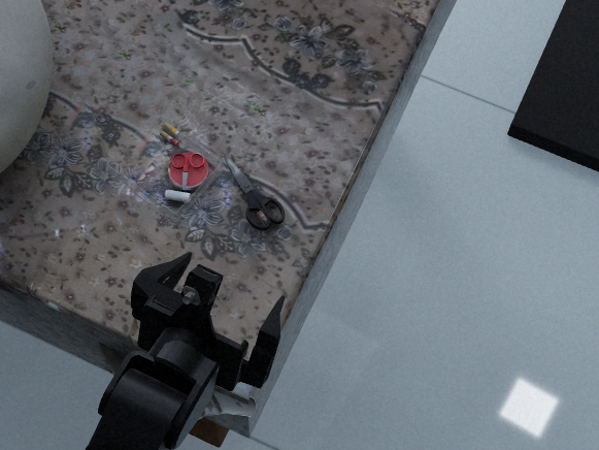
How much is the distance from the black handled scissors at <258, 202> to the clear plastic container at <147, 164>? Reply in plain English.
Just about 0.5 ft.
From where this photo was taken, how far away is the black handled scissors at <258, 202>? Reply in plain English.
That's 4.2 ft.
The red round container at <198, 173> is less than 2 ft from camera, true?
No
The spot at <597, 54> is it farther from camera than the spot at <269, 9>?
Yes
